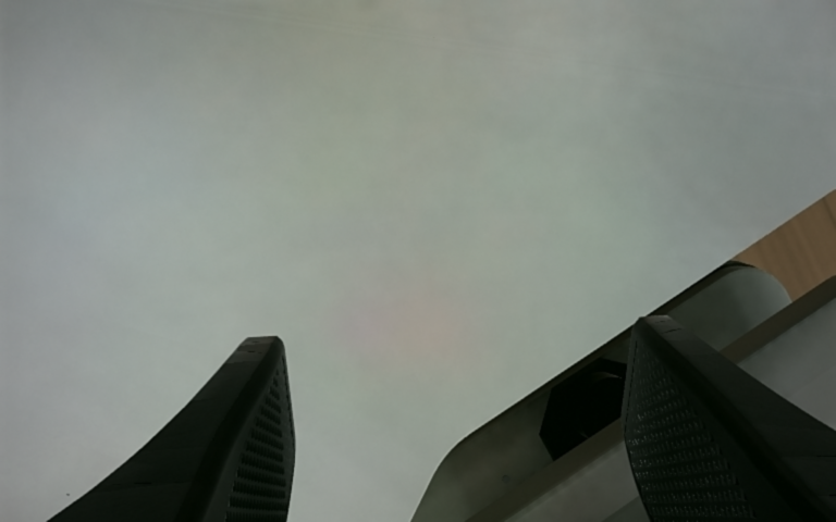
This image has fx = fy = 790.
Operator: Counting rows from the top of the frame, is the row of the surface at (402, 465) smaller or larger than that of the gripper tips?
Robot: Larger
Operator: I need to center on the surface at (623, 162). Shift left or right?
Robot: Right
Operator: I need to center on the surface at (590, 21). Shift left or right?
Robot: Right
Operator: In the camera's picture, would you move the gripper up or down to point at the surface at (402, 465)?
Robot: Down
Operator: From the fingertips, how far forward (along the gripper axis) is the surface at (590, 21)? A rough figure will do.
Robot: Approx. 28 centimetres
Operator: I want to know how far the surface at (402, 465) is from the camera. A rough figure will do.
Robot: Approx. 36 centimetres
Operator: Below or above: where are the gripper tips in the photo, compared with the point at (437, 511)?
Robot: Above
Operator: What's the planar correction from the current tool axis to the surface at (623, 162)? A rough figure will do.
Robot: Right by 10 centimetres, down by 6 centimetres
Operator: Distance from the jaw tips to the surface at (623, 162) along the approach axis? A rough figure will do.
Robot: Approx. 25 centimetres
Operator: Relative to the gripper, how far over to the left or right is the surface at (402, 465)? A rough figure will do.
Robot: Left by 1 centimetre
